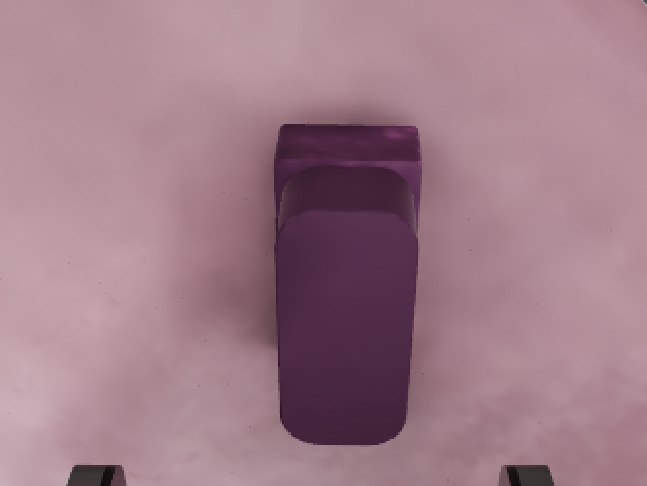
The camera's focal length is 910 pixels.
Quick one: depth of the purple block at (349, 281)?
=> 0.183 m
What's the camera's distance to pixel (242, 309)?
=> 0.234 m
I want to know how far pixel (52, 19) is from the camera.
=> 0.200 m
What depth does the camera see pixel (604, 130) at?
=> 0.208 m
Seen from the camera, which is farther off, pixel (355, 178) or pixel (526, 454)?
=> pixel (526, 454)
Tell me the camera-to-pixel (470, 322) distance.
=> 0.234 m
